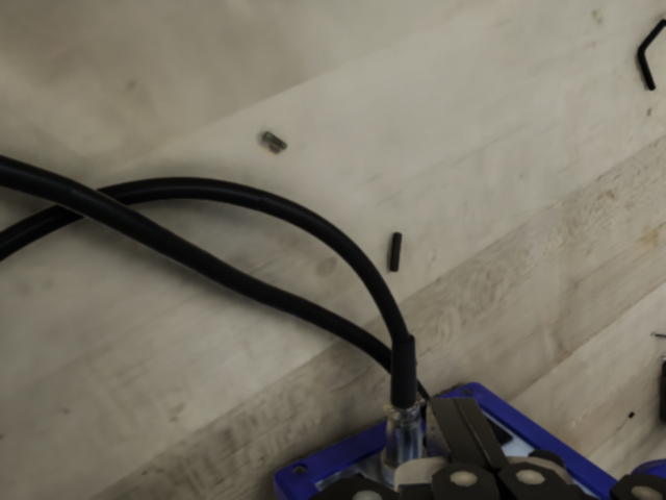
[request] The black cable at pixel (175,245) or the spot at pixel (336,120): which one is farther away from the camera?
[reply] The spot at pixel (336,120).
[request] I'd like the distance from the camera to the short black offcut at pixel (394,264).
[reply] Roughly 8.8 inches.
[request] Give me the depth of the hex key at pixel (660,24).
[reply] Roughly 10.2 inches.
[request] Depth to the spot at pixel (613,32), please.
[reply] Roughly 9.8 inches.
[request] How far off is the spot at pixel (260,396) from whoever took this picture?
[reply] Roughly 8.5 inches.
